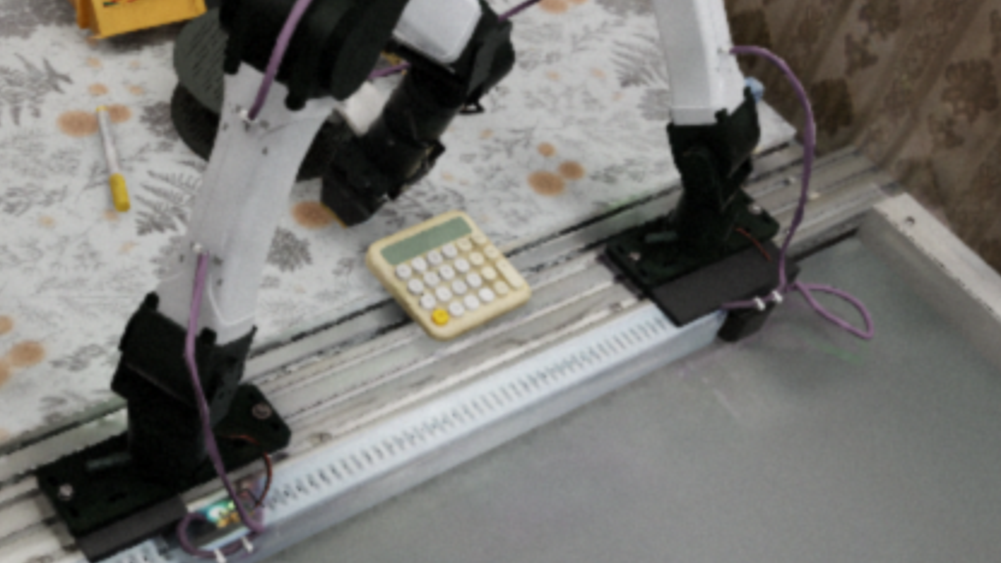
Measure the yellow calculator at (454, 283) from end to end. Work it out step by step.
Physical size ≈ 12.7 cm
Opposite edges: (406, 228), (488, 322)
Size in the image = √((488 - 406)² + (322 - 228)²) = 125 px
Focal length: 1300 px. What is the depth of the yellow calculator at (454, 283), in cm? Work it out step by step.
Distance from the camera = focal length · physical size / size in the image = 1300 · 12.7 / 125 = 132.1 cm
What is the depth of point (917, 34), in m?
1.41
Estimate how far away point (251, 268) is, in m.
0.93
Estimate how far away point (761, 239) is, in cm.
136.5
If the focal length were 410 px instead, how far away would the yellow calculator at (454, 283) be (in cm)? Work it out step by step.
Distance from the camera = focal length · physical size / size in the image = 410 · 12.7 / 125 = 41.7 cm
